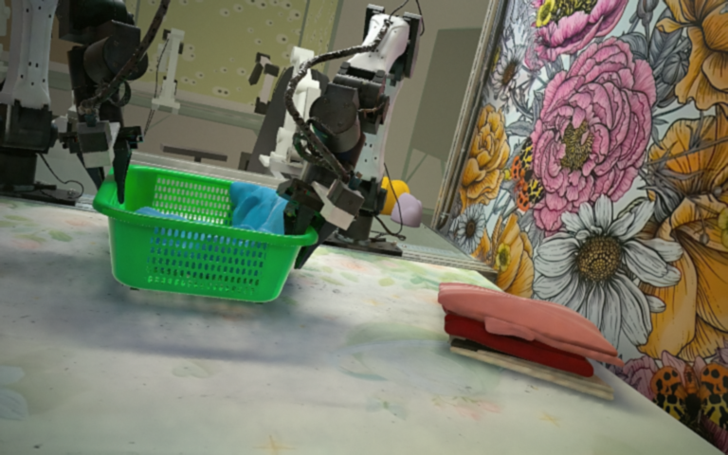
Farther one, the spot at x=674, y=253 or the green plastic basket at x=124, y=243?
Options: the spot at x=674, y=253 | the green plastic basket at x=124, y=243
the spot at x=674, y=253
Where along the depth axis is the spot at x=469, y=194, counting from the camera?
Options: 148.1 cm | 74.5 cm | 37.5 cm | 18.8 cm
148.1 cm
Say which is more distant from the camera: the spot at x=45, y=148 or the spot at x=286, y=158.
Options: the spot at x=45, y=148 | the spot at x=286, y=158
the spot at x=286, y=158
